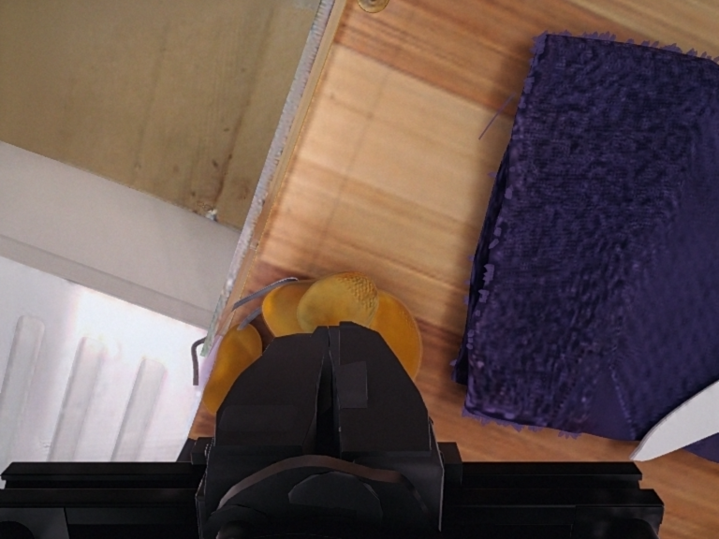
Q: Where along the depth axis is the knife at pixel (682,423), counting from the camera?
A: ~16.4 centimeters
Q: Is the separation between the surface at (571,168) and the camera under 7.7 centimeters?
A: no
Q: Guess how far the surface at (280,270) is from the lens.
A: ~16.2 centimeters
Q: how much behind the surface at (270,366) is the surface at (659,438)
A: ~6.2 centimeters
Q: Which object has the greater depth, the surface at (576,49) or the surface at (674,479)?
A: the surface at (674,479)
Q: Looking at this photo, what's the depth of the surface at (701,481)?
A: ~18.1 centimeters
